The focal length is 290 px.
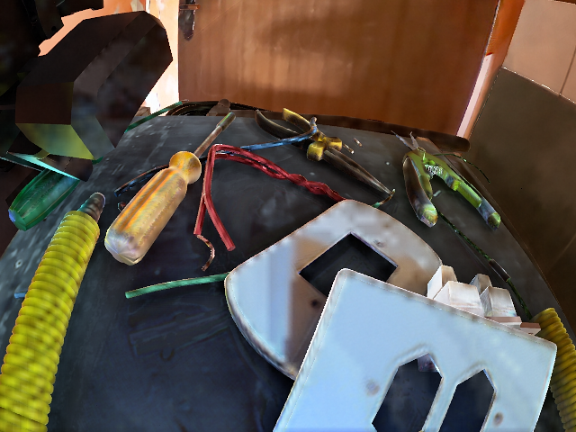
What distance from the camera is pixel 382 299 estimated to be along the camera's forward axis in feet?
0.326

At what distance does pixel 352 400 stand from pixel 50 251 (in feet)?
0.477

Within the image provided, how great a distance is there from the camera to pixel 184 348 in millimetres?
116

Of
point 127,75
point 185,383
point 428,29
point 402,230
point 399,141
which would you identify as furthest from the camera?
point 428,29

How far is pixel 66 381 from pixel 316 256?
141 millimetres

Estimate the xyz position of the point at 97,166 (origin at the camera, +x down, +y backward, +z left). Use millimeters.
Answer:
(-42, -211, 163)

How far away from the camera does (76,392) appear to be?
3.43 inches

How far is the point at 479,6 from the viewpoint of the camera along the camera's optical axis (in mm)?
392

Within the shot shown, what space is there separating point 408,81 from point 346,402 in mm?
644

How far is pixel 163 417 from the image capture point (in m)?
0.091

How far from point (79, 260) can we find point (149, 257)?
4.2cm

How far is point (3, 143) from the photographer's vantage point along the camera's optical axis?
10.7 centimetres

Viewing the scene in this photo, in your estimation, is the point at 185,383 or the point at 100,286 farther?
the point at 100,286

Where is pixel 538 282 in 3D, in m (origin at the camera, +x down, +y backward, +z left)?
(0.053, -0.170, -0.202)

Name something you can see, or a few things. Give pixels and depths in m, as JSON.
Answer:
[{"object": "red wire", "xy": [199, 228], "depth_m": 0.153}, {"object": "yellow conduit", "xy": [69, 252], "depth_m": 0.112}, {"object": "white cover plate", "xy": [286, 315], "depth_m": 0.123}, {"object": "green snips", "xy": [414, 170], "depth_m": 0.234}, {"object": "green screwdriver", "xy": [25, 212], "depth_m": 0.116}]

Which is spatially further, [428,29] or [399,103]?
[399,103]

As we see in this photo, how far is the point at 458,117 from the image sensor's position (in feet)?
1.811

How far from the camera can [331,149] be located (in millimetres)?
252
